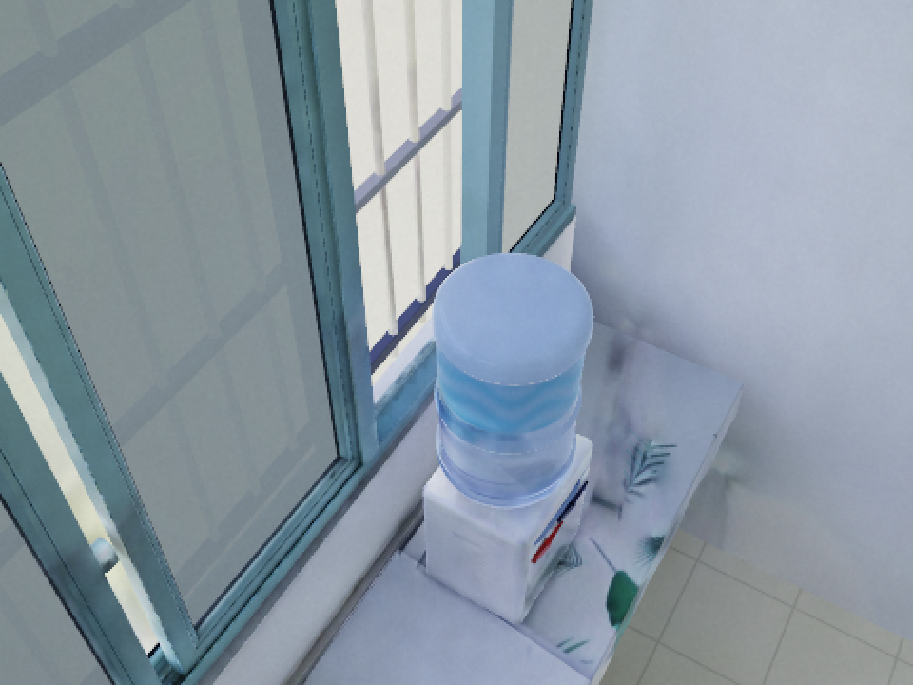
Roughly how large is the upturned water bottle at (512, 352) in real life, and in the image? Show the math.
True size ≈ 46.5 cm
Edge pixels: (512, 253), (512, 508)
Size in the image = 508 − 253 = 255 px
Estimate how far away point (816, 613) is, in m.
2.94
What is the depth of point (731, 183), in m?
2.19
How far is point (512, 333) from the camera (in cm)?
157.7
